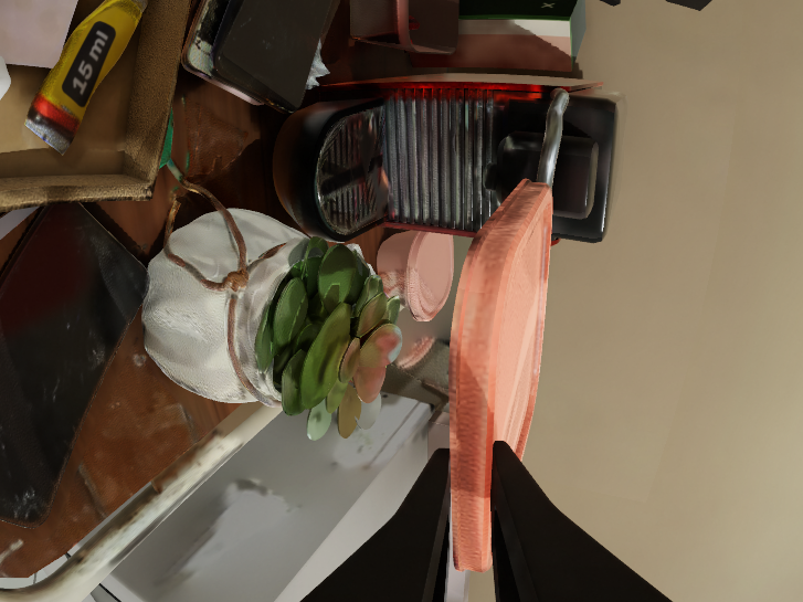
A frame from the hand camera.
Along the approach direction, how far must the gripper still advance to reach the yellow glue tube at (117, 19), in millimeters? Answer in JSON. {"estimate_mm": 112}
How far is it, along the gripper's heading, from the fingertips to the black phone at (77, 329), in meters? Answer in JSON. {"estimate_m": 0.075}
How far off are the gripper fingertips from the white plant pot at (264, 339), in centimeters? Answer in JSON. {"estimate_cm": 13.5}
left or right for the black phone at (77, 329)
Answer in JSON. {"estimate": "left"}
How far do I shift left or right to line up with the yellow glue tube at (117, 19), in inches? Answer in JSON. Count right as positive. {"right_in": -6.0}
